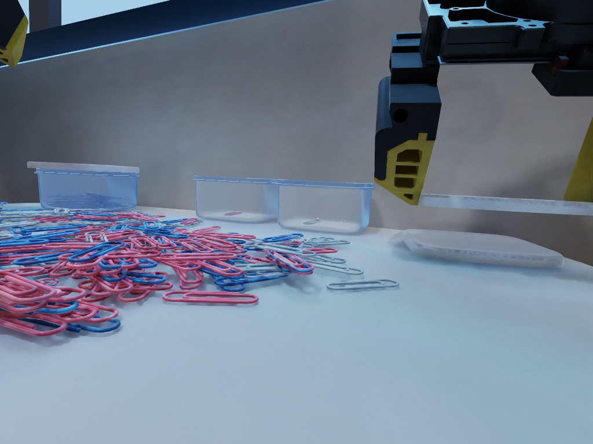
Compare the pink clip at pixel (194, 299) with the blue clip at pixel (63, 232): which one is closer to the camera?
The pink clip
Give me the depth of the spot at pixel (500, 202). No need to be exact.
About 0.16 m
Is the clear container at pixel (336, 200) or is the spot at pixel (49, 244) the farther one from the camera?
The clear container at pixel (336, 200)
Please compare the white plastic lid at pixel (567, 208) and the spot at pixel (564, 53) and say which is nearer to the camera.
The spot at pixel (564, 53)
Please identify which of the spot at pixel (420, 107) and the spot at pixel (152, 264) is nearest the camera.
The spot at pixel (152, 264)
